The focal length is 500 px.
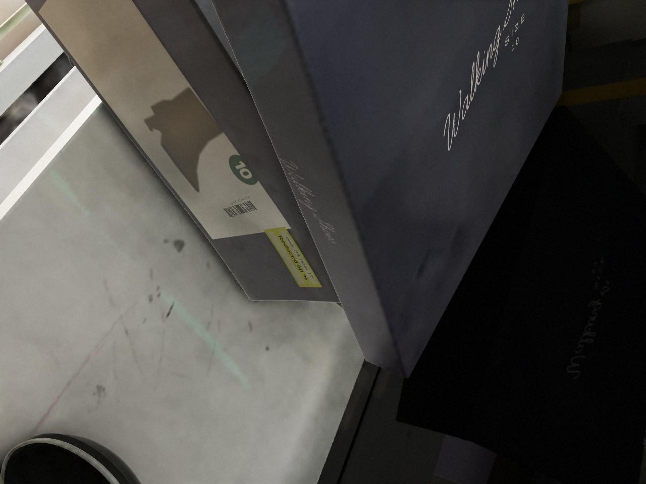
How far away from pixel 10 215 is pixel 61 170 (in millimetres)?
35

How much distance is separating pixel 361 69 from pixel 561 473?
24.9cm

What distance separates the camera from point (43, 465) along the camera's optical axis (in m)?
0.244

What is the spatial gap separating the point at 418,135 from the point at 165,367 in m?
0.206

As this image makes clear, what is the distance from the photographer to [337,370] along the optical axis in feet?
1.416

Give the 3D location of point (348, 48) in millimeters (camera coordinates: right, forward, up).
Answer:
(9, 175, 68)

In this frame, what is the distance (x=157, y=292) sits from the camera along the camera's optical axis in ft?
1.005

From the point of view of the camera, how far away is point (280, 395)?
1.250ft

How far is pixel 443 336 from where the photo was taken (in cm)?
37.7

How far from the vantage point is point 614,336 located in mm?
310

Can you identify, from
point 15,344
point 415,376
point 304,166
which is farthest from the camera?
point 415,376

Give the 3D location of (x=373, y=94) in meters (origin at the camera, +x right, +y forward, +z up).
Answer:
(0.020, 0.197, 0.058)

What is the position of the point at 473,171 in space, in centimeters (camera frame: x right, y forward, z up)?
(9.7, 31.9, 4.5)

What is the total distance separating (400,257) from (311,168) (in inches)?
3.29

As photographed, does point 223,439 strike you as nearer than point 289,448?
Yes

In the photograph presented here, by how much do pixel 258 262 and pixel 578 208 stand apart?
0.249 meters

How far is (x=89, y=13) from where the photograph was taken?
0.769 feet

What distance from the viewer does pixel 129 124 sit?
11.01 inches

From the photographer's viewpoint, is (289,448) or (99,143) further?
(289,448)

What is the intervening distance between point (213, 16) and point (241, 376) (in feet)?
0.769

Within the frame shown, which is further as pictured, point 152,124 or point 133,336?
point 133,336

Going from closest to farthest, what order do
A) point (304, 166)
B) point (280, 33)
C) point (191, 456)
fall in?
point (280, 33), point (304, 166), point (191, 456)

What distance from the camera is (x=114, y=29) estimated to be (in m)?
0.232
